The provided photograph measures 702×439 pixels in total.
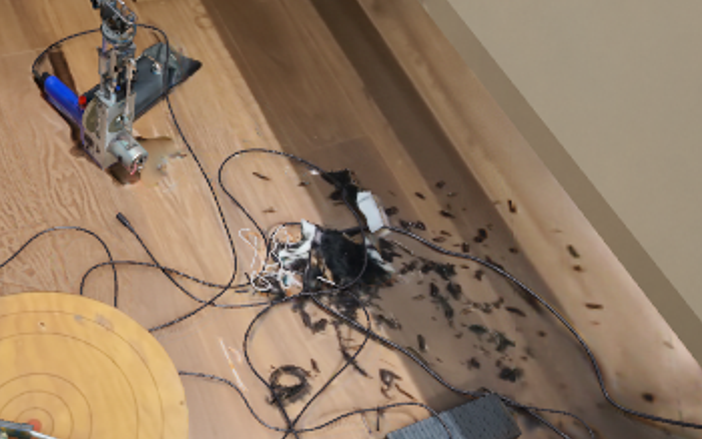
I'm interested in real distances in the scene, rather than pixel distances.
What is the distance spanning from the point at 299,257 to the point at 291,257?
0.039 feet

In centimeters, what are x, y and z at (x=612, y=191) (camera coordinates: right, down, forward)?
(28.7, -3.2, 110.9)

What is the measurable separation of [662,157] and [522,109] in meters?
0.21

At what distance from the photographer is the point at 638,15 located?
0.99 metres

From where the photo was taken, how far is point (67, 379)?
1176 mm

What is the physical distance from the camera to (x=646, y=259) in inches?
43.26

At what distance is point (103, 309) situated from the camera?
1.24m

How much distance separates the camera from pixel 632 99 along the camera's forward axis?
40.85 inches

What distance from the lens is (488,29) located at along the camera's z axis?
1.20 m

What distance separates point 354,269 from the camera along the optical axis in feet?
4.96

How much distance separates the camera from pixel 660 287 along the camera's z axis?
1.09 m

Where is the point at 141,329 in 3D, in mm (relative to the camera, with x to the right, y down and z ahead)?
(-257, 134, 1233)

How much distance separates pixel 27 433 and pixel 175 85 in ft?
2.31

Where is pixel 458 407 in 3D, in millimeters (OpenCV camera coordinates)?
(146, 256, 1397)

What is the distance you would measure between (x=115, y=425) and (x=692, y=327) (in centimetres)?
64.6

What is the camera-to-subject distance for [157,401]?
1.19 metres
